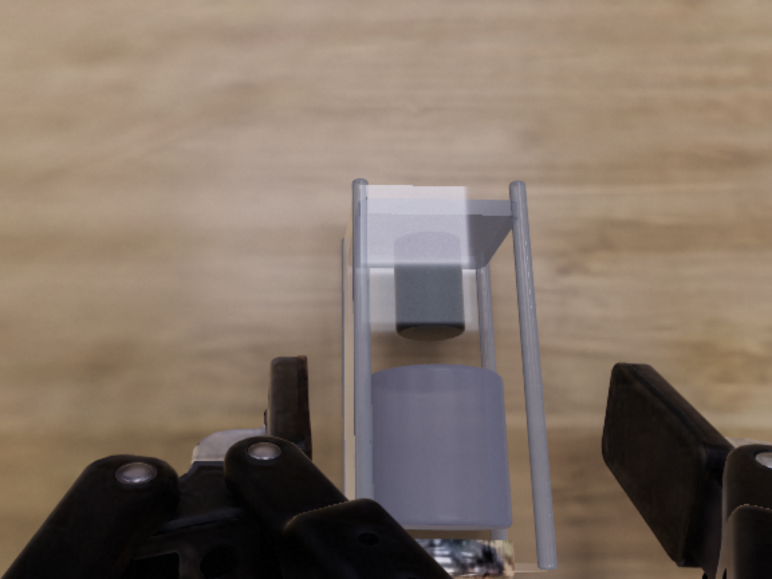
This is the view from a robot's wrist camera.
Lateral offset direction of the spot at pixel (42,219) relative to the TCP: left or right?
Left.
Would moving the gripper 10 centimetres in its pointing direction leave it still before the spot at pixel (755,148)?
No.
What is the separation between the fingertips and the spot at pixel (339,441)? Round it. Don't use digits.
Three centimetres.
